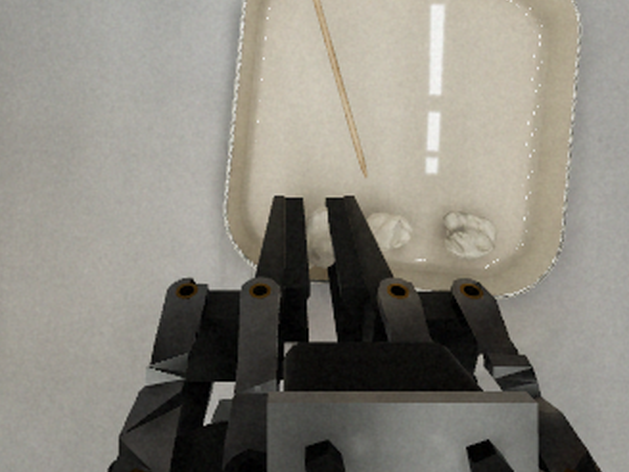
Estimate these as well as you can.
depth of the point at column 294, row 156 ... 195 mm
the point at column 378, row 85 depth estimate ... 191 mm
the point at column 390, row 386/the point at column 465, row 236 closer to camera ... the point at column 390, row 386
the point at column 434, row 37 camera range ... 189 mm
